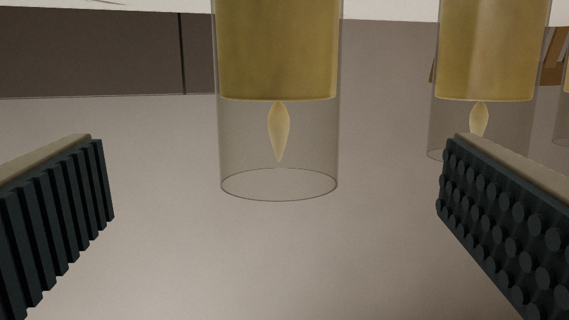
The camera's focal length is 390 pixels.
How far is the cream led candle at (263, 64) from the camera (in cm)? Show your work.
Actual span ≈ 4.8 cm
Opposite edges: (213, 64), (341, 64)
Apparent span = 341 − 213 = 128 px
Distance = focal length × actual span ÷ apparent span = 390 × 4.8 ÷ 128 = 14.6 cm
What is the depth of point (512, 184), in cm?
6.3
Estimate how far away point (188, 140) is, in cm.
144.0
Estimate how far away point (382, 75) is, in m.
1.661
